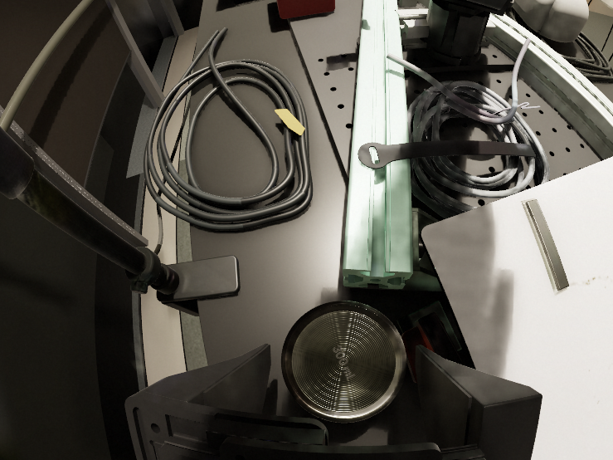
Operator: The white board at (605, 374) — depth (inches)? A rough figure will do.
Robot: 5 inches
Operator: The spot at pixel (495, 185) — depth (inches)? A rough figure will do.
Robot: 8 inches
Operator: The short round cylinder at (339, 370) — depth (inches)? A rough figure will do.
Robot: 5 inches
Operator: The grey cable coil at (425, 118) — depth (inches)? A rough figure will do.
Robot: 9 inches
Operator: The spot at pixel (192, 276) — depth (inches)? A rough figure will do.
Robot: 9 inches
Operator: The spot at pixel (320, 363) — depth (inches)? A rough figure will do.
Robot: 5 inches
